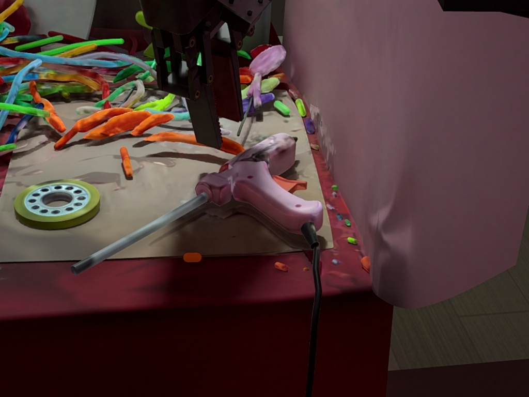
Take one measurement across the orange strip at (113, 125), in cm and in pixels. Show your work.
True size ≈ 6.5 cm
Edges: (83, 136), (151, 113)
Apparent size = √((151 − 83)² + (136 − 113)²) = 72 px
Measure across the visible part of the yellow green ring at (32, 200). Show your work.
True size ≈ 6.8 cm
Edges: (14, 204), (100, 204)
Apparent size = 100 − 14 = 86 px
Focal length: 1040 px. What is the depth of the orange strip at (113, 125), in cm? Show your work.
Distance = focal length × true size ÷ apparent size = 1040 × 6.5 ÷ 72 = 93.9 cm
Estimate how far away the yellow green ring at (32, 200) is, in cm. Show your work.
Distance = focal length × true size ÷ apparent size = 1040 × 6.8 ÷ 86 = 82.2 cm
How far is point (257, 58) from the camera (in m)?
1.044
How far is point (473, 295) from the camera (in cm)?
204.2
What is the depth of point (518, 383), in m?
1.800
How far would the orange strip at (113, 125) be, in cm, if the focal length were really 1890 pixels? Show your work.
Distance = focal length × true size ÷ apparent size = 1890 × 6.5 ÷ 72 = 170.6 cm
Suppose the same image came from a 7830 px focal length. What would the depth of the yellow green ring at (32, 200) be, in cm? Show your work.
Distance = focal length × true size ÷ apparent size = 7830 × 6.8 ÷ 86 = 619.1 cm
